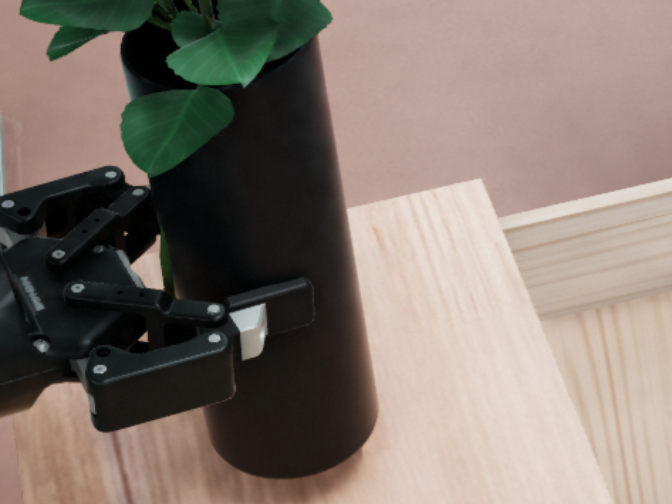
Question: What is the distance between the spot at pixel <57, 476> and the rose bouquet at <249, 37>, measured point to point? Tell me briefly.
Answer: Roughly 324mm in a straight line.

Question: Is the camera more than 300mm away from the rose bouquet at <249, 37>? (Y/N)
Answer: Y

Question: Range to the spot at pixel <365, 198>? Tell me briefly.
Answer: 1534mm from the camera.

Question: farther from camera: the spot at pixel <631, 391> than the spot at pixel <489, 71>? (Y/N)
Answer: N

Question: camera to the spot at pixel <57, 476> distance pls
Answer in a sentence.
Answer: It's 1065mm away.

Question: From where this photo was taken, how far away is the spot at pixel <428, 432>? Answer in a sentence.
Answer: I'd say 1054mm.

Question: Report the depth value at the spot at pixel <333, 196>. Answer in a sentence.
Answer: It's about 941mm away.

